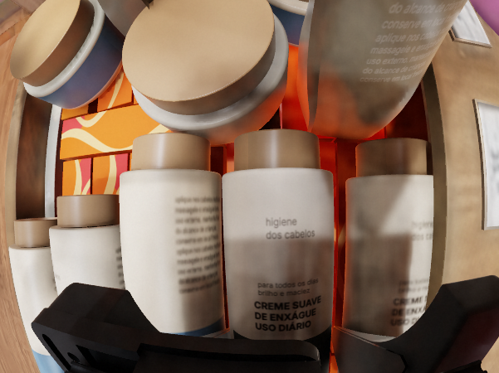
Operator: How far do I need to slide sideways to line up with the spot at [151, 41] (millimetres)? Use signs: + is left.
Robot: 65
Operator: gap between jaw tips and the spot at [22, 127] (millimetres)?
Robot: 257
Operator: How far must the fingertips go to be at the spot at [334, 176] (millimetres)?
Robot: 104
Operator: Give the depth of the spot at [151, 41] relative to the camera. In millimetres, please.
Robot: 98
